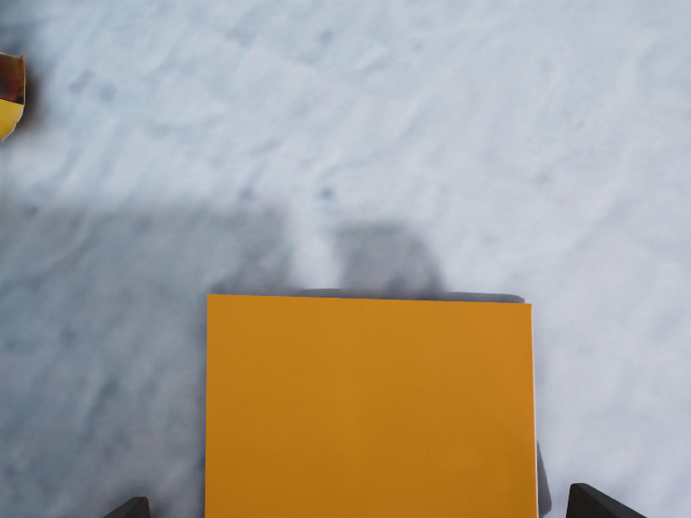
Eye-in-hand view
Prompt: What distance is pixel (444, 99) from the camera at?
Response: approx. 11.8cm

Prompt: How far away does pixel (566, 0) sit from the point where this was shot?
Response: approx. 11.8cm

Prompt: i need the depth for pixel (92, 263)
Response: approx. 11.6cm

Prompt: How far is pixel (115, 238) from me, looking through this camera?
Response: approx. 11.7cm

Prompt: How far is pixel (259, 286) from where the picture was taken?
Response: approx. 11.5cm

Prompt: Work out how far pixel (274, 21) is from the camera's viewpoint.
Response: approx. 12.1cm

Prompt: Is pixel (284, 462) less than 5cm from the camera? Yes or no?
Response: no

